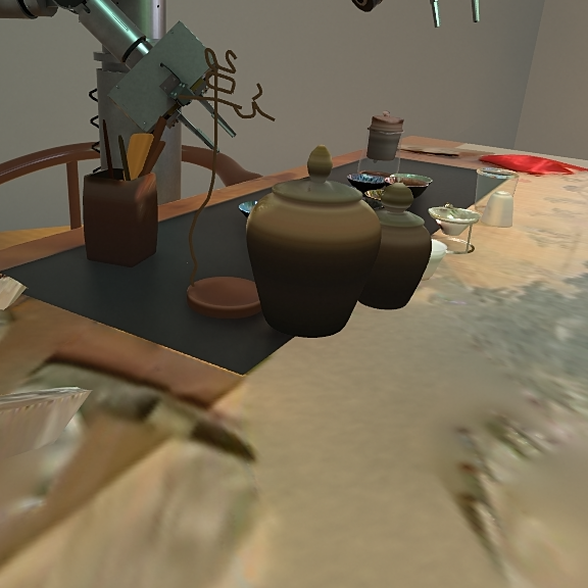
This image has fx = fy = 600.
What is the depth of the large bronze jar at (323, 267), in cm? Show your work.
True size ≈ 11.3 cm
Edge pixels: (250, 261), (370, 272)
Size in the image = √((370 − 250)² + (272 − 261)²) = 121 px
Depth = focal length × true size / size in the image = 600 × 11.3 / 121 = 56.0 cm
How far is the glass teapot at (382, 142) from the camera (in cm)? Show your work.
True size ≈ 7.7 cm
Edge pixels: (365, 140), (401, 146)
Size in the image = √((401 − 365)² + (146 − 140)²) = 36 px
Depth = focal length × true size / size in the image = 600 × 7.7 / 36 = 128.3 cm
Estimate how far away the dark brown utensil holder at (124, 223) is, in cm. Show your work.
True size ≈ 12.4 cm
Edge pixels: (120, 168), (120, 266)
Size in the image = 266 − 168 = 98 px
Depth = focal length × true size / size in the image = 600 × 12.4 / 98 = 75.9 cm
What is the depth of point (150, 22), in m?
1.079
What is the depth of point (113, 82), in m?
1.087
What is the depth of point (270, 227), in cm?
53.3
